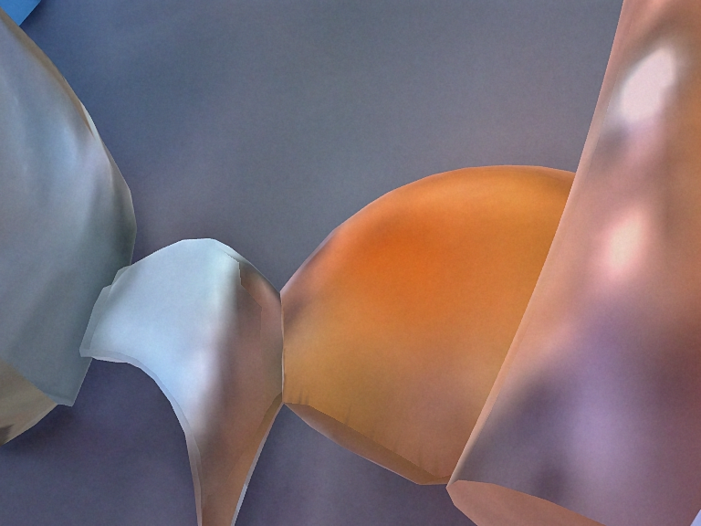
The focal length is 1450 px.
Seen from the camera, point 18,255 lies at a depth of 43.4 centimetres.
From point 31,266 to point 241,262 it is 7.3 centimetres.
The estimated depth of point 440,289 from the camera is 39.2 centimetres.
